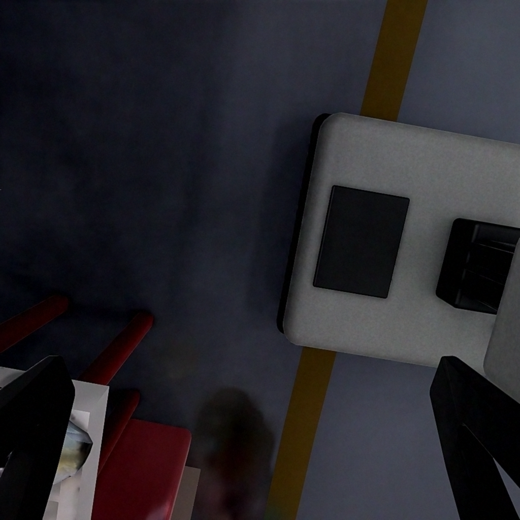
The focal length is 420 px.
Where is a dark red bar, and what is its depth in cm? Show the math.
Position in the image: (117, 354)
Edge pixels: (109, 343), (126, 359)
Span in pixels = √((126 - 109)² + (359 - 343)²) = 23 px
Actual span ≈ 4.6 cm
Depth = focal length × actual span / span in pixels = 420 × 4.6 / 23 = 84.0 cm
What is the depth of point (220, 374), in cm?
105.6
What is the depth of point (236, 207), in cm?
98.1
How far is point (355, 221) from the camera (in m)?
0.791
